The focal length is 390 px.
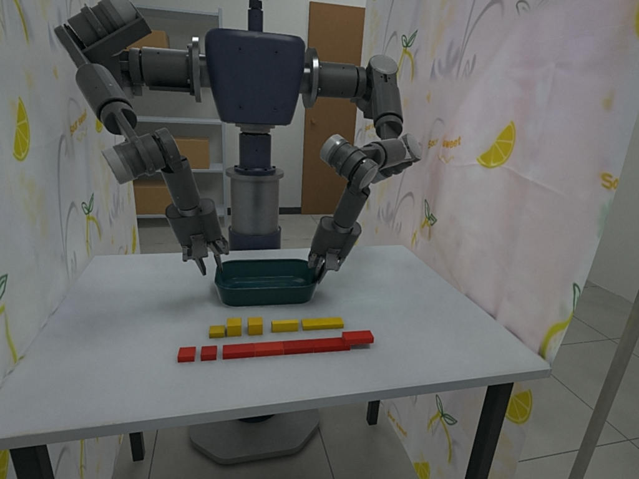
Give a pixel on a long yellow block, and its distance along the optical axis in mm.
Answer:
[327,322], 839 mm

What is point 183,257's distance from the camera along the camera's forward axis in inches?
32.09

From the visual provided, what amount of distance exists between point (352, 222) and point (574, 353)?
1.947 meters

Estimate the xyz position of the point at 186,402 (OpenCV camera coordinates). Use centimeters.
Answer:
(-21.1, 25.9, 61.9)

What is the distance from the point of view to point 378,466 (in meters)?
1.371

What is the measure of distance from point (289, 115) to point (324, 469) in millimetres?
1184

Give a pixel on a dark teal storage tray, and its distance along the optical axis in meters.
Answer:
[277, 275], 1.047 meters

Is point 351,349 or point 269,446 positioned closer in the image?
point 351,349

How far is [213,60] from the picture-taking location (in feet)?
3.459

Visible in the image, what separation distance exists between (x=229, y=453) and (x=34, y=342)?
0.852 m

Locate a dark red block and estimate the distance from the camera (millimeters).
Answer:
(302, 348), 749 millimeters

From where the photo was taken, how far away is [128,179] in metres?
0.594

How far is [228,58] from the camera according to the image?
3.442 feet

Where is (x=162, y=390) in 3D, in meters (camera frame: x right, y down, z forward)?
(-0.258, 0.249, 0.640)

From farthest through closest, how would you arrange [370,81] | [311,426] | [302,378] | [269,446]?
1. [311,426]
2. [269,446]
3. [370,81]
4. [302,378]

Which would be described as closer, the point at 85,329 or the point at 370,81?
the point at 85,329

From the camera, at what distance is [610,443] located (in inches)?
60.02

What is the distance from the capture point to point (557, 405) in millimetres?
1707

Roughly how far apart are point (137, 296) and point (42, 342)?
0.214 metres

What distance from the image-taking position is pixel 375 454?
141.9cm
